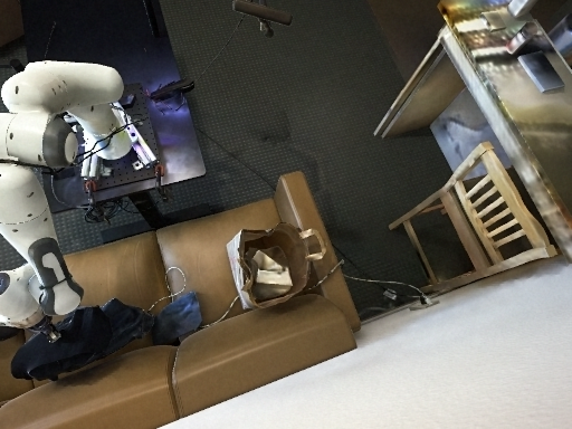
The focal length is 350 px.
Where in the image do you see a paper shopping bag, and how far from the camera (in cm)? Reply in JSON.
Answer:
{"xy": [286, 234], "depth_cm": 141.1}

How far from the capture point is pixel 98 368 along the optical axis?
119.2cm

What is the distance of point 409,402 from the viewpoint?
49.4 cm

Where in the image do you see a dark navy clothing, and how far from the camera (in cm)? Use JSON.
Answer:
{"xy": [78, 341], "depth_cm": 112.2}

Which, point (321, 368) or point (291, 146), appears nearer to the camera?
point (321, 368)

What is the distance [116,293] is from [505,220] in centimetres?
176.7

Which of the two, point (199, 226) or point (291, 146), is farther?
point (291, 146)

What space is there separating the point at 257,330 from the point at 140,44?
135.9 cm

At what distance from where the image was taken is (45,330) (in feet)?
3.33

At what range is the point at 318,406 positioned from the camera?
25.19 inches

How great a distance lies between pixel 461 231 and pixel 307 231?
0.86 meters

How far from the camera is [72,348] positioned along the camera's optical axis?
1.11m

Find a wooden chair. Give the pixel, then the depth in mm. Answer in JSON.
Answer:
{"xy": [489, 222], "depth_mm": 1437}

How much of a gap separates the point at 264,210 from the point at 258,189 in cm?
55.3

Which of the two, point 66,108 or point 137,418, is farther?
point 137,418

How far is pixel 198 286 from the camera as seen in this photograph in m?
1.52

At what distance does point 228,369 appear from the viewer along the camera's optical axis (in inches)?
42.21

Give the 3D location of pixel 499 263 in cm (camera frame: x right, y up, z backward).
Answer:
(89.8, -20.4, -145.3)

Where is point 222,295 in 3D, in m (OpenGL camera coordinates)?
(-0.277, -0.356, -1.520)

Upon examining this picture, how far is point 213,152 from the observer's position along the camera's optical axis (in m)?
2.27
